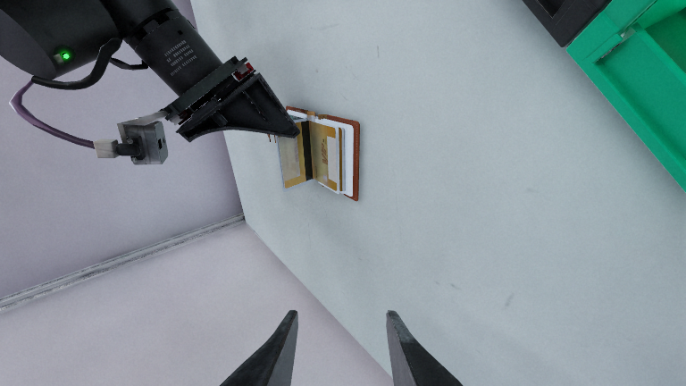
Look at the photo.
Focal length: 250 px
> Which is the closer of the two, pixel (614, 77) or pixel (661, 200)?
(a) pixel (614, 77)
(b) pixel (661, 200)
a
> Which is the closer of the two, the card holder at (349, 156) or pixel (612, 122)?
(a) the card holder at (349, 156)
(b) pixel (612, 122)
b
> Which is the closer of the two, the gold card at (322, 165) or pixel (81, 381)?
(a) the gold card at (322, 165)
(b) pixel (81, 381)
a
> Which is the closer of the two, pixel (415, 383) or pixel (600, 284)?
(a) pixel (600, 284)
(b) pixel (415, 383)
b
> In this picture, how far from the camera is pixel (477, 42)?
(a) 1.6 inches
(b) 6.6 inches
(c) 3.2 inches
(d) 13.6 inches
b
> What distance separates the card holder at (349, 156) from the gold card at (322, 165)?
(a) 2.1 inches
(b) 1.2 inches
a
